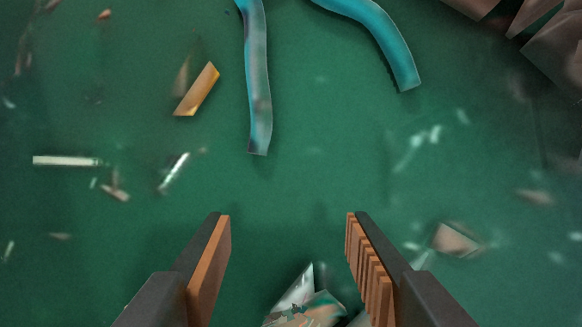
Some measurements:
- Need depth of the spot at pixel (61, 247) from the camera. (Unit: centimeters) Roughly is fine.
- Around 16 cm
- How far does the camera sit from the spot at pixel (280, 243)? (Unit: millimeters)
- Around 166 mm
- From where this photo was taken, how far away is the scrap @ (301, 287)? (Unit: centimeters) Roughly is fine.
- Around 16 cm
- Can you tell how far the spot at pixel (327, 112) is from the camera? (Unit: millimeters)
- Around 172 mm
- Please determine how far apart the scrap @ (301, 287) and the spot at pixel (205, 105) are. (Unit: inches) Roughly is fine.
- Around 5 in
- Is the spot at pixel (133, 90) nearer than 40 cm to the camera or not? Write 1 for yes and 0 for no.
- 1
